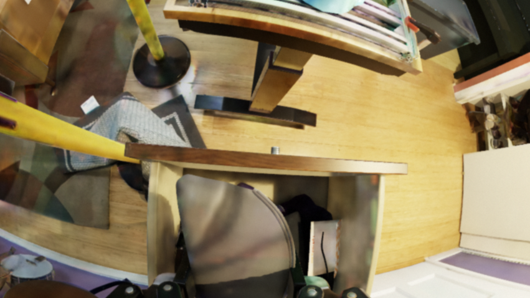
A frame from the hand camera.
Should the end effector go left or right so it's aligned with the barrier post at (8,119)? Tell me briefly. Left, as far as I can tell.
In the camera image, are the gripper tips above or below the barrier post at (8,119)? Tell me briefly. In the camera image, the gripper tips are below the barrier post at (8,119).
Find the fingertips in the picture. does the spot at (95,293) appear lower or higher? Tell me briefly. In the picture, the spot at (95,293) appears lower than the fingertips.
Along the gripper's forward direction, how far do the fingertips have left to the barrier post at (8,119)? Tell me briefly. Looks like 9.4 centimeters.
